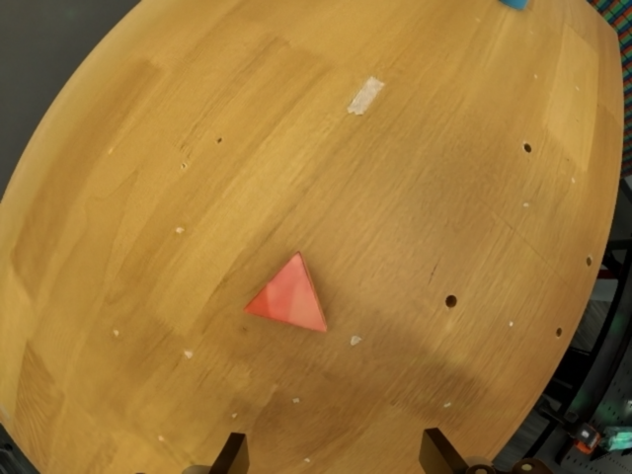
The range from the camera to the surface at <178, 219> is 20 cm.
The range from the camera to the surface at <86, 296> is 19 cm.
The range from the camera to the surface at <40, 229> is 19 cm.
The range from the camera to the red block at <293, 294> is 15 cm.
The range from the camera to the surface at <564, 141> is 21 cm.
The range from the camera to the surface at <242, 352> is 19 cm.
